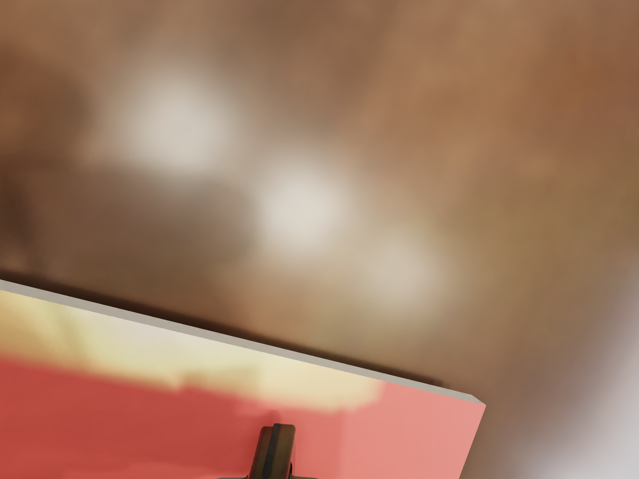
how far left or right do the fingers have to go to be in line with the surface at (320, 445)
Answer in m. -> 0.014 m right
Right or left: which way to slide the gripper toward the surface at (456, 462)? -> Right
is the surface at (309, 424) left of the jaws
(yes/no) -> No
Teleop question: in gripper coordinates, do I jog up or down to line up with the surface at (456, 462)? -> Down
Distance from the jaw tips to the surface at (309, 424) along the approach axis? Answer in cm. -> 1.0 cm
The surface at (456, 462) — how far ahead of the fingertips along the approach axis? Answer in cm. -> 3.5 cm
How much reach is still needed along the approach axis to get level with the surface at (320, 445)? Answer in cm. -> 1.3 cm
